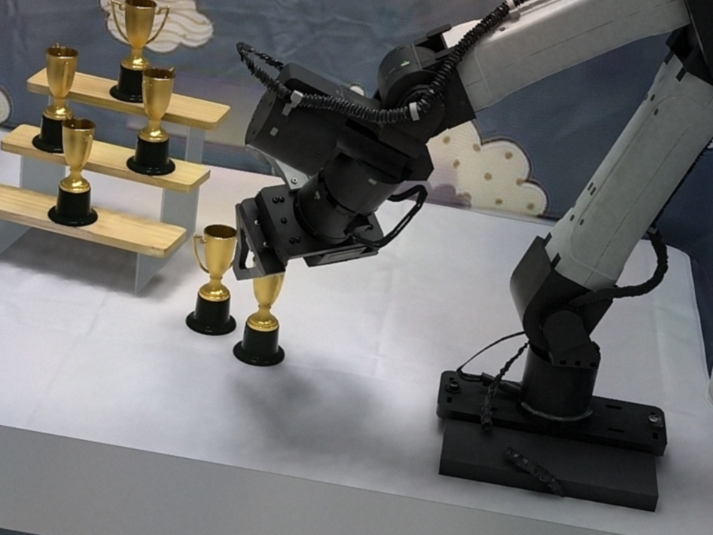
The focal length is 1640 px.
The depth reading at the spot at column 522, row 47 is 4.1 feet.
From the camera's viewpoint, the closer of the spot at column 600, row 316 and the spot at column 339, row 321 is the spot at column 600, row 316.
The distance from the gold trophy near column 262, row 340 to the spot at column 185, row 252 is 0.7 feet.
